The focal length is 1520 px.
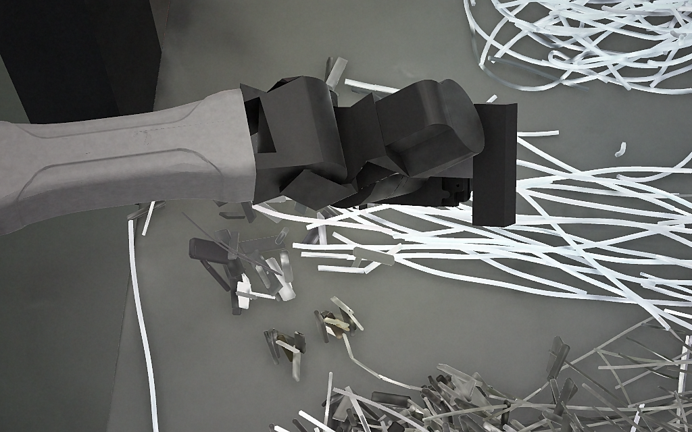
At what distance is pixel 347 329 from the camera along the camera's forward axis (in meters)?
1.314

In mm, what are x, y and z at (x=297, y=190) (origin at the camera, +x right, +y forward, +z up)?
(-33, 1028, 17)

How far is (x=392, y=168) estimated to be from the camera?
1.055 m

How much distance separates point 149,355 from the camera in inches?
51.24

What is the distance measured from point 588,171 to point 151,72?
0.834 m

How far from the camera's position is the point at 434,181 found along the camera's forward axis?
1.163 meters

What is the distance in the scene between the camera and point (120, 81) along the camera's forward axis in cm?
187.7

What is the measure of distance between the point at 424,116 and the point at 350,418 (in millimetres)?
306

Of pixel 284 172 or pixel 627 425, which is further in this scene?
pixel 627 425

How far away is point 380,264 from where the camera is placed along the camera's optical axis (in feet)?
4.381

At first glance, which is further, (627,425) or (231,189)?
(627,425)

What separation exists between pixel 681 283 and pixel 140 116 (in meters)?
0.550

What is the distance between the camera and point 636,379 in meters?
1.304

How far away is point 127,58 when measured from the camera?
1882 mm

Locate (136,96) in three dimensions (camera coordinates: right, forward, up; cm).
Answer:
(-27.2, 196.9, 15.5)

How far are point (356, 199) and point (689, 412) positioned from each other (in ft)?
1.272

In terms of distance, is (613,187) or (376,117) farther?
(613,187)
